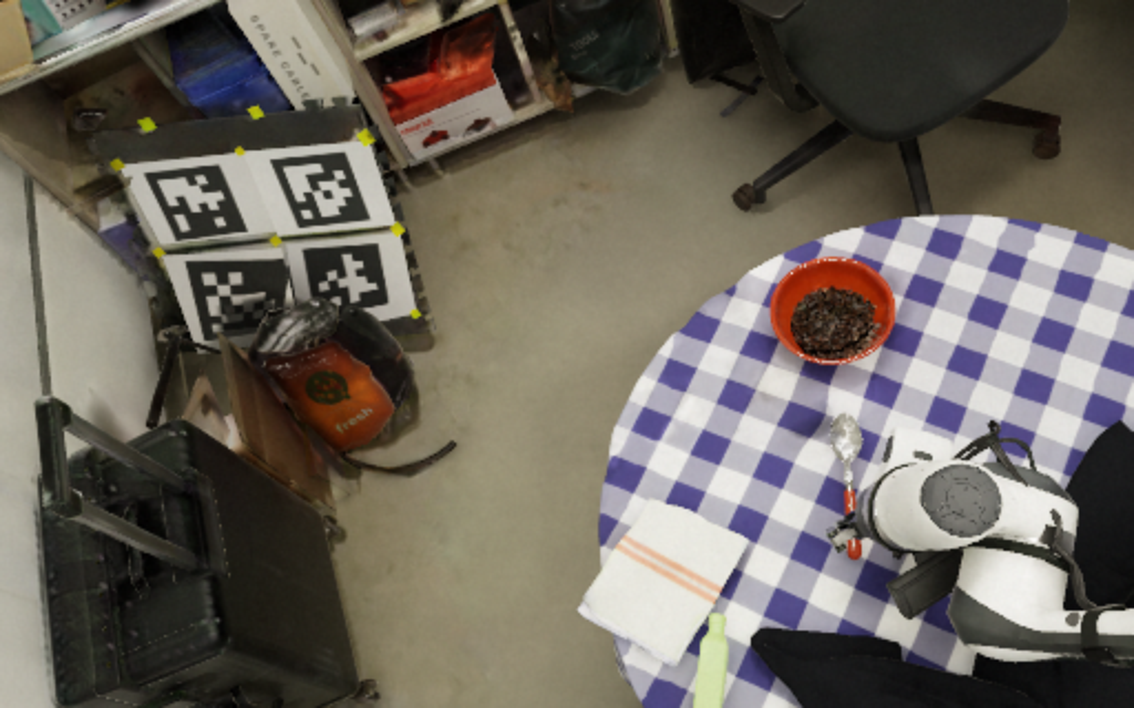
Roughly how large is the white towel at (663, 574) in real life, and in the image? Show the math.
Real span ≈ 18.0 cm
Edges: (627, 639), (697, 515)
Span in pixels = √((697 - 627)² + (639 - 515)²) = 142 px
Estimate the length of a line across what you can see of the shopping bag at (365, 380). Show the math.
Real span ≈ 25.5 cm
Edges: (309, 426), (403, 351)
Span in pixels = √((403 - 309)² + (426 - 351)²) = 120 px
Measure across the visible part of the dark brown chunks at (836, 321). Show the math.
Real span ≈ 11.4 cm
Edges: (790, 331), (874, 314)
Span in pixels = √((874 - 790)² + (331 - 314)²) = 86 px
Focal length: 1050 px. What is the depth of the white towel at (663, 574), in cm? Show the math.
Depth = focal length × real span / span in pixels = 1050 × 18.0 / 142 = 133.1 cm
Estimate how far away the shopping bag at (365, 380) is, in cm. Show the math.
Depth = focal length × real span / span in pixels = 1050 × 25.5 / 120 = 223.1 cm
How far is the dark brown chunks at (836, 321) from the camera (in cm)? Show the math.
Depth = focal length × real span / span in pixels = 1050 × 11.4 / 86 = 139.2 cm
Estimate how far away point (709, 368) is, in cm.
147.4
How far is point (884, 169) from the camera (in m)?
2.40
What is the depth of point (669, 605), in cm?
132.0
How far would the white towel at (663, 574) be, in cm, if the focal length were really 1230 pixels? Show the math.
Depth = focal length × real span / span in pixels = 1230 × 18.0 / 142 = 155.9 cm
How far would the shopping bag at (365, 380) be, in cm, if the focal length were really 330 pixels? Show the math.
Depth = focal length × real span / span in pixels = 330 × 25.5 / 120 = 70.1 cm
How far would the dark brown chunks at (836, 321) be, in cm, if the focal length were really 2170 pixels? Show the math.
Depth = focal length × real span / span in pixels = 2170 × 11.4 / 86 = 287.7 cm
